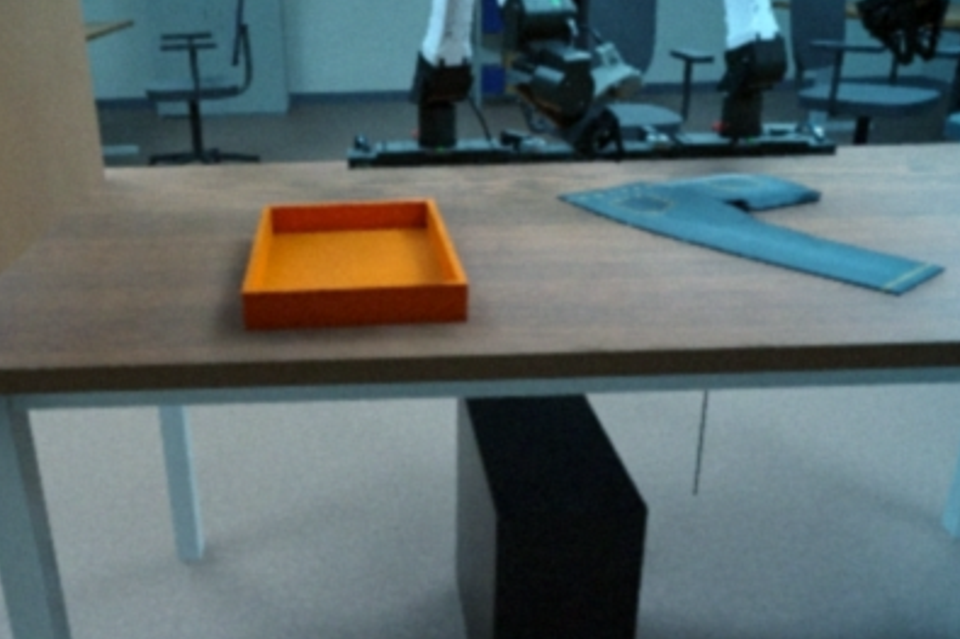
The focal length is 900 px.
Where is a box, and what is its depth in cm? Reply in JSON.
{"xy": [334, 270], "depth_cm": 98.5}
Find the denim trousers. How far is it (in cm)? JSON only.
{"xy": [667, 210], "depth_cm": 116.7}
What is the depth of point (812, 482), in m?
1.912
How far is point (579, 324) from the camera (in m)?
0.840
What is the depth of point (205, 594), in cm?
162.8
